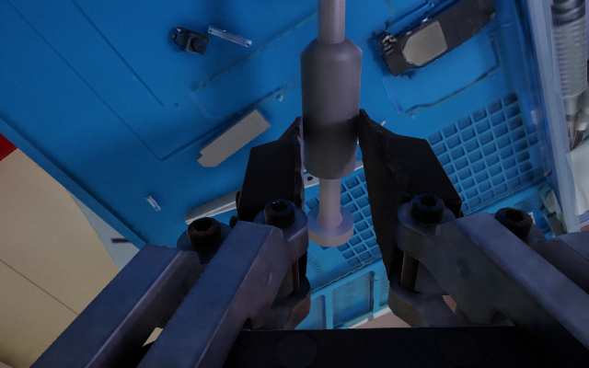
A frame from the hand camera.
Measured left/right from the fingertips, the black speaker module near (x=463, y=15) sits 0.06 meters right.
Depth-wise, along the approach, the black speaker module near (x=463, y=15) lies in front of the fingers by 0.05 meters.
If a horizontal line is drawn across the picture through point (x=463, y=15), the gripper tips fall below it.
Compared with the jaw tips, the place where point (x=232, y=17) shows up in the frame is higher.
